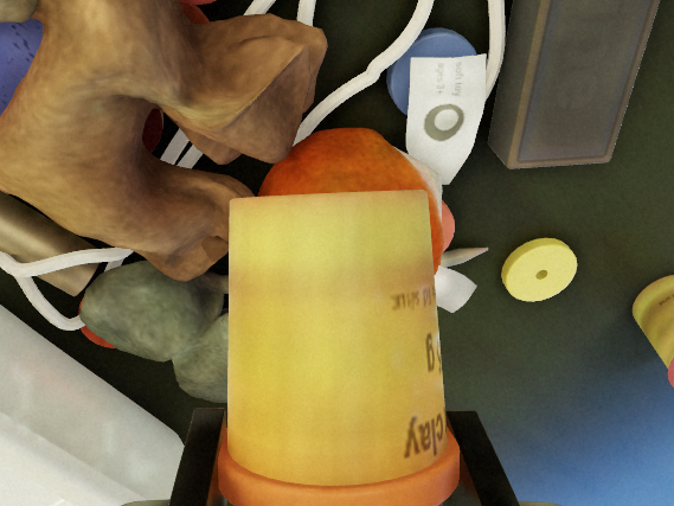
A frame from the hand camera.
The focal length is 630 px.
<question>How far is the yellow disc located at (537, 279) from the end of the gripper fingers, in centimeters? No need to be exact. Format: JSON</question>
<answer>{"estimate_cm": 24}</answer>
